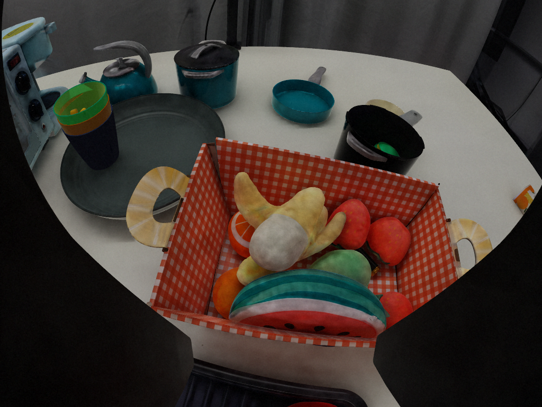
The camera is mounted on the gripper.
Can you tell how far the teal frying pan seen at 311,96 is from the camera? Answer: 51.7 cm.
What's the depth of the green cup seen at 72,97 in this frame? Answer: 29.9 cm.
If you measured from the camera, would the dark pot lid seen at 200,54 or the point at 436,281 be closer? Answer: The point at 436,281.
Depth of the point at 290,197 from the viewer? Answer: 31.0 cm.
Give me the depth of the point at 446,202. Answer: 39.5 cm.
What depth does the camera see the point at 443,328 at? Answer: 4.8 cm.
How far is the green cup seen at 72,97 located from the teal frying pan seen at 311,96? Answer: 42.0 cm.
Along the viewing direction, how far away is the point at 192,337? Answer: 25.5 cm.
